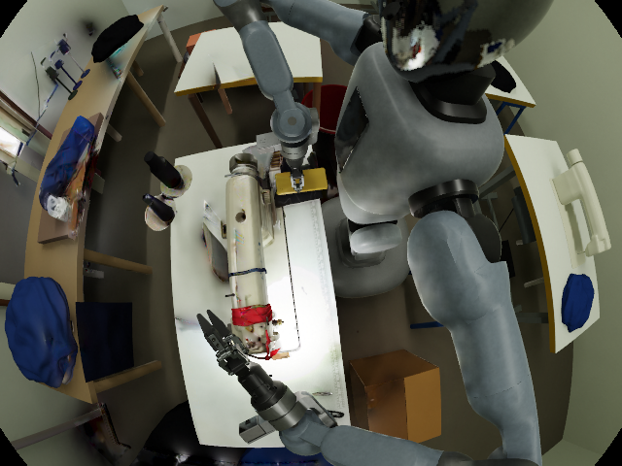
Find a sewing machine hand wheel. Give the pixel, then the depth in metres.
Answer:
(249, 159), 0.642 metres

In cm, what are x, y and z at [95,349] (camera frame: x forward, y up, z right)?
(76.0, -52.3, -97.0)

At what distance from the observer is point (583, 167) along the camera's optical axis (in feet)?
2.168

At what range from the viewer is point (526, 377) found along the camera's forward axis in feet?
0.583

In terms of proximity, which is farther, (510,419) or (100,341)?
(100,341)

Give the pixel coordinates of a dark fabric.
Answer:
(308,194)

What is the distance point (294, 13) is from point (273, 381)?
68.9cm

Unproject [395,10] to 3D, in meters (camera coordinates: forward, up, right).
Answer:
(0.202, 0.260, 0.098)

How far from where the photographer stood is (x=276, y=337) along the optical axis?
508 mm

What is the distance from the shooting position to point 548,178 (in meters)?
0.868

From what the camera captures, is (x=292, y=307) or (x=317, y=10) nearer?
(x=317, y=10)

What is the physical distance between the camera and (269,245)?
78.2 centimetres

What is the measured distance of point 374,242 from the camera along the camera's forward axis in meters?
0.622

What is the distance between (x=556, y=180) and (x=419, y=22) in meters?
1.352

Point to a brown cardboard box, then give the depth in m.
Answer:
[380,387], 0.900 m

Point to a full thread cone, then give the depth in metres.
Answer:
[154, 160], 0.537 metres

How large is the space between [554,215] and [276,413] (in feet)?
4.527

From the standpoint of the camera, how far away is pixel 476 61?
16.5 cm

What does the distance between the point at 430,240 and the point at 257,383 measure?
1.102ft

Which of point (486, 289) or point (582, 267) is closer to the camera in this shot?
point (486, 289)

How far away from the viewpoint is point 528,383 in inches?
6.83
